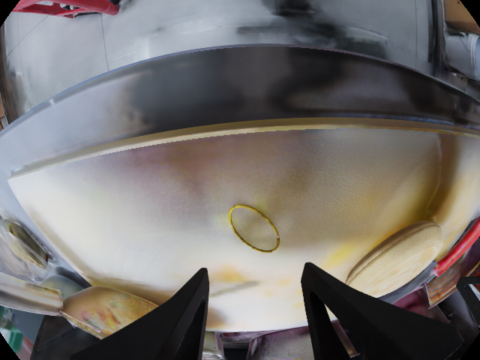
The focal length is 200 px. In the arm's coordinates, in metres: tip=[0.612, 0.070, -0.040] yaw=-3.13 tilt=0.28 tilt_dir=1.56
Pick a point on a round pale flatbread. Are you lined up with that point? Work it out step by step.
Round pale flatbread: at (402, 261)
Going straight down, the gripper lands at: (253, 230)
Error right in the image ~ 0.122 m
Error up in the image ~ -0.024 m
Image right, in the arm's axes = (cos(yaw), sin(yaw)) = (cos(-3.13), sin(-3.13)) = (-1.000, -0.012)
Image up, in the arm's axes = (-sin(yaw), cos(yaw)) = (0.012, -1.000)
Move = error right * image right + error up * image up = 0.122 * (-1.000, -0.012) + (-0.024) * (0.012, -1.000) = (-0.122, 0.023) m
Goal = tip + move = (0.612, 0.070) + (-0.122, 0.023) = (0.490, 0.093) m
Distance to move = sqrt((-0.122)**2 + 0.023**2) = 0.124 m
Lined up (within 0.02 m)? 0.124 >= 0.02, so no
